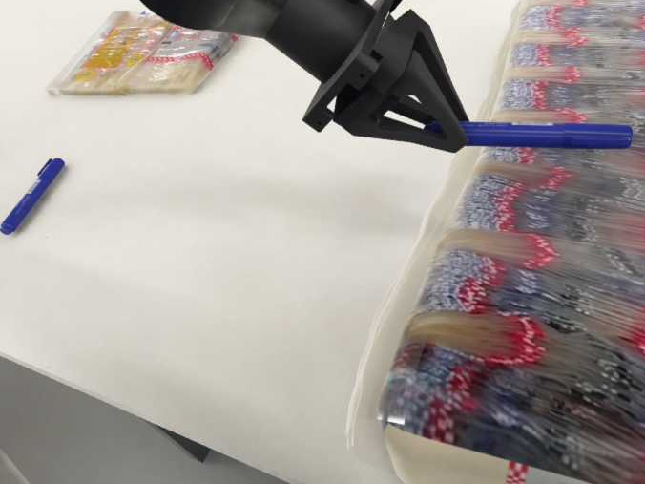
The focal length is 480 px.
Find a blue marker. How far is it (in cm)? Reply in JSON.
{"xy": [506, 136], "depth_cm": 32.3}
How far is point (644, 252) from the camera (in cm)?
30.9
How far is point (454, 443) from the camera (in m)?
0.254
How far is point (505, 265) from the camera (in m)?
0.320
